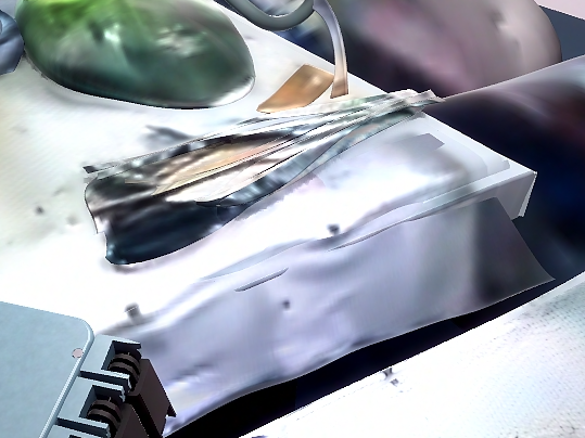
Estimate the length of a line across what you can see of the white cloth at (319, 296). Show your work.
Actual size ≈ 10.6 cm
Endpoints: (298, 245), (343, 355)
Size in the image = √((343 - 298)² + (355 - 245)²) = 119 px
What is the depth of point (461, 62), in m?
1.401
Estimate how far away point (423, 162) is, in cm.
61.5
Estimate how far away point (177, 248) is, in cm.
50.6
